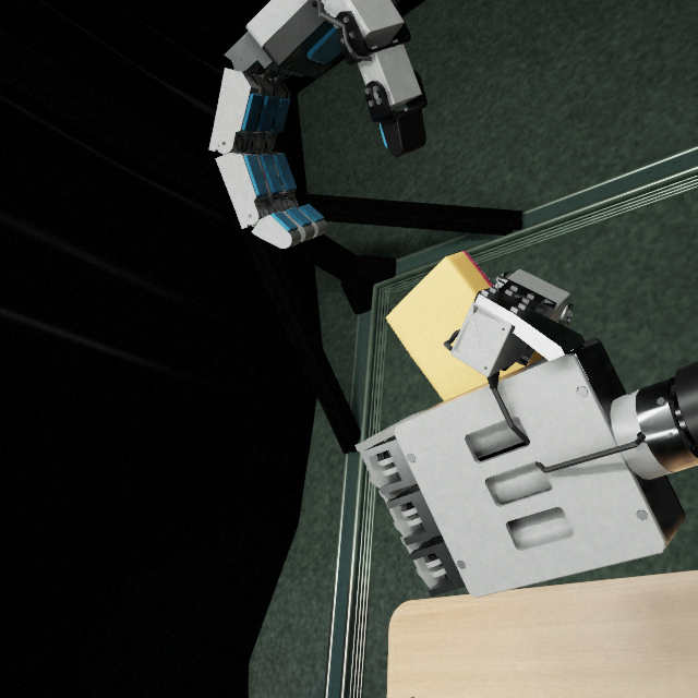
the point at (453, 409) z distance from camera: 43 cm
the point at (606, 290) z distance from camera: 152 cm
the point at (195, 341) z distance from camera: 176 cm
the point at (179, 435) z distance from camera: 172 cm
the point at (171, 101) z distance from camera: 203 cm
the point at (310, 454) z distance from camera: 191 cm
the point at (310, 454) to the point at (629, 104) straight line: 99 cm
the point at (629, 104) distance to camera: 164 cm
